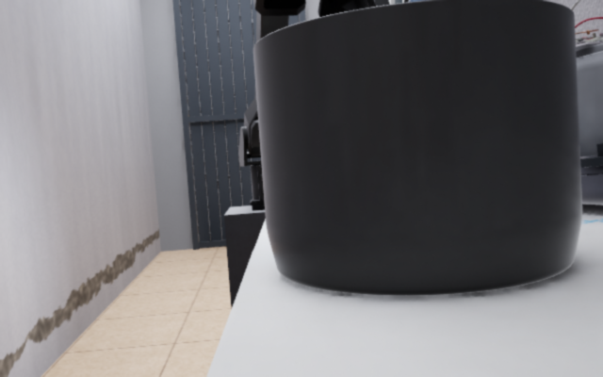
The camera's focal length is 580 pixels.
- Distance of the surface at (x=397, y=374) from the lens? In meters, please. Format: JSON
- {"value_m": 0.20}
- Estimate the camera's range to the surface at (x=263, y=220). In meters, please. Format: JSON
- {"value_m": 0.86}
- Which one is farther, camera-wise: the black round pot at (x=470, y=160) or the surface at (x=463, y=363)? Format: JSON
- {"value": "black round pot at (x=470, y=160)"}
